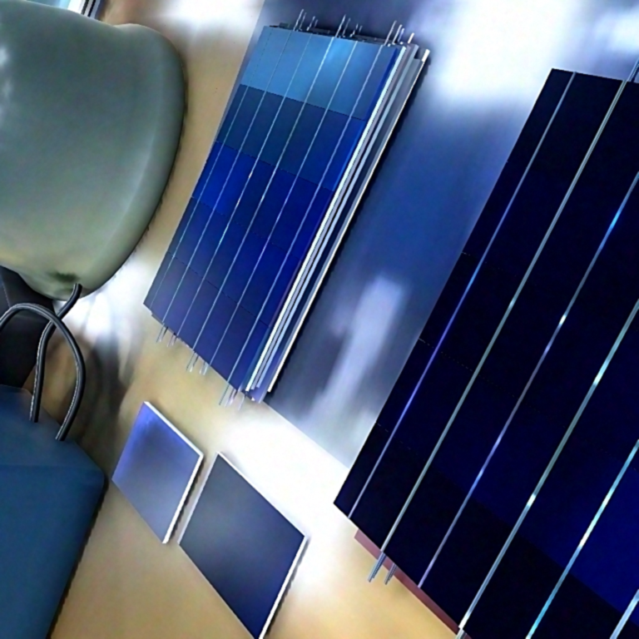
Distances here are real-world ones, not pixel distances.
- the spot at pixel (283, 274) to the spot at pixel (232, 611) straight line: 14.6 centimetres
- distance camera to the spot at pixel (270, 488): 32.9 centimetres
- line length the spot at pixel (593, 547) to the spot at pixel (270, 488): 16.2 centimetres
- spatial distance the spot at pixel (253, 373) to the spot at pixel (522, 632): 16.6 centimetres
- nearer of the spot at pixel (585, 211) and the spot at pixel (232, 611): the spot at pixel (585, 211)
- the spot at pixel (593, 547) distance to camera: 19.6 centimetres
